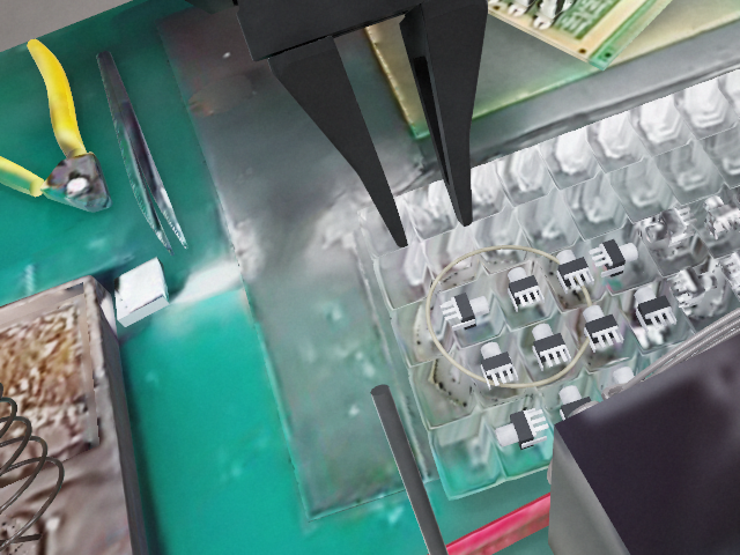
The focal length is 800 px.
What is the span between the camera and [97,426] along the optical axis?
0.296m

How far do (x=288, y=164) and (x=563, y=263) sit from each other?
0.129m

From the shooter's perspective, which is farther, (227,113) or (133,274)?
(227,113)

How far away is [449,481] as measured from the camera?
264 mm

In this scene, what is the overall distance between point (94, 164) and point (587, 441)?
0.921ft

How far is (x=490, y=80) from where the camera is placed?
349mm

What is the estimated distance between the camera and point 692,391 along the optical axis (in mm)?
150

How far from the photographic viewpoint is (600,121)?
1.044 ft

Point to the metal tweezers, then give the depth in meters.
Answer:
(124,126), 0.371 meters

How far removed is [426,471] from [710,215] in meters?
0.136

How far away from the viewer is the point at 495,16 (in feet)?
1.174

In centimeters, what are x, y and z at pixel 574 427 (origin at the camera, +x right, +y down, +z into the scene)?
(3.9, 2.8, 15.1)

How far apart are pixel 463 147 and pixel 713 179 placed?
10.8cm

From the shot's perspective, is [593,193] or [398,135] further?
[398,135]

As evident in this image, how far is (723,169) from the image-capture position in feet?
0.996

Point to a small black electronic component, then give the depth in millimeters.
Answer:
[468, 310], 283 millimeters

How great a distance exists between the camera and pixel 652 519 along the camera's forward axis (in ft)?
0.462

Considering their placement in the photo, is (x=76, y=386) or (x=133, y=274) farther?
(x=133, y=274)

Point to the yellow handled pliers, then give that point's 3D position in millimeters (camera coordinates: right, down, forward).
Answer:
(78, 178), at (-132, -45, 358)

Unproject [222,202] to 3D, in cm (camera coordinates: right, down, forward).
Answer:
(-6.4, -3.2, 34.3)
